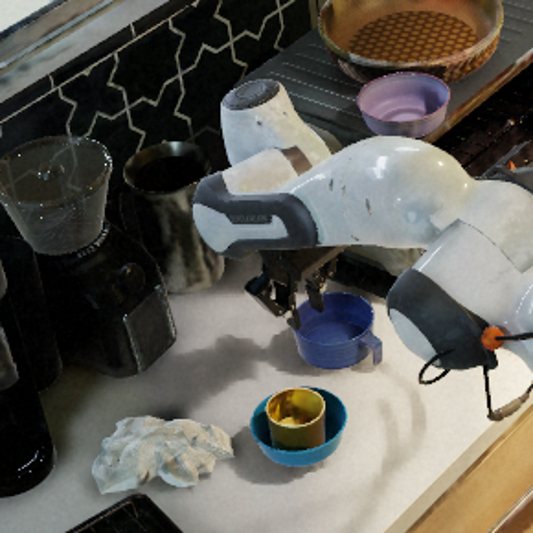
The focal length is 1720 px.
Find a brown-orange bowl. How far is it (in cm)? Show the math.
Pixel: (453, 35)
Edges: (318, 25), (501, 25)
Size in pixels = 501 − 318 = 183 px
Actual size ≈ 24.7 cm
Depth = focal length × actual size ÷ size in pixels = 1720 × 24.7 ÷ 183 = 232.2 cm
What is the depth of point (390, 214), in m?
1.604
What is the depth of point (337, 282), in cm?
235.6
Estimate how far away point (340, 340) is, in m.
2.250
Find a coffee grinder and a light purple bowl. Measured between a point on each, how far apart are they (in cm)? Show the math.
Coffee grinder: pixel (43, 175), depth ≈ 217.1 cm
Light purple bowl: pixel (385, 116), depth ≈ 220.5 cm
Gap across the image ≈ 43.8 cm
Depth gap = 220.5 − 217.1 = 3.4 cm
Straight-line distance = √(gap across the image² + depth gap²) = √(43.8² + 3.4²) = 43.9 cm
